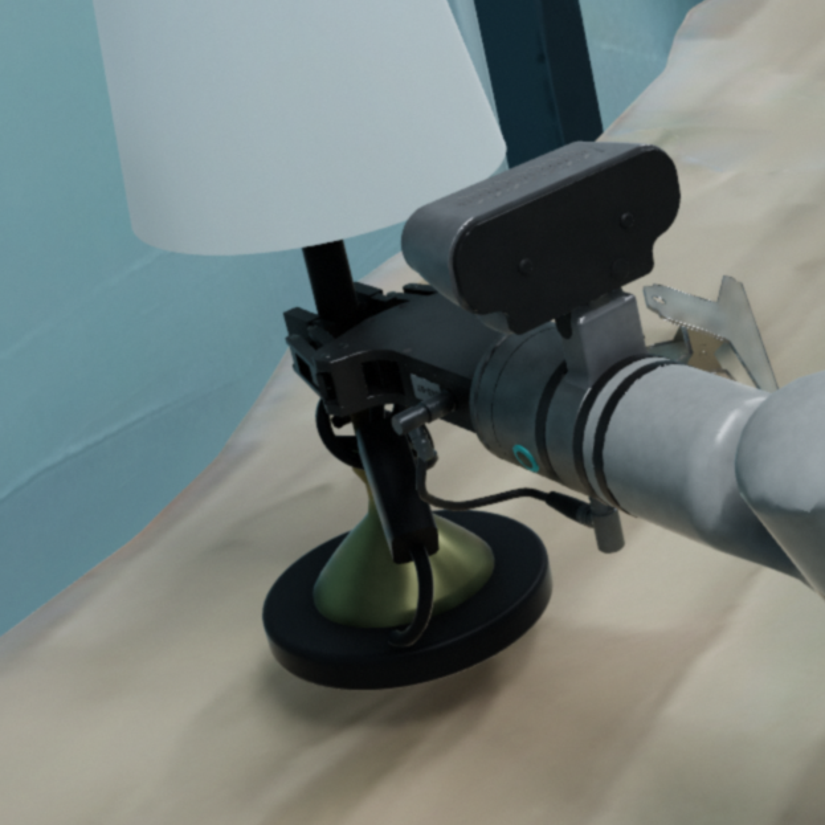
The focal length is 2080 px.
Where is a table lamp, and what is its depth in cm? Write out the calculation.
Pixel: (325, 40)
Edges: (106, 78), (454, 18)
Size in the image = √((454 - 106)² + (78 - 18)²) = 353 px
Physical size ≈ 13.8 cm
Distance = focal length × physical size / size in the image = 2080 × 13.8 / 353 = 81.3 cm
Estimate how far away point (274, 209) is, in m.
0.798
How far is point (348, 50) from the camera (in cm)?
79.1
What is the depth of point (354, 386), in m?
0.834
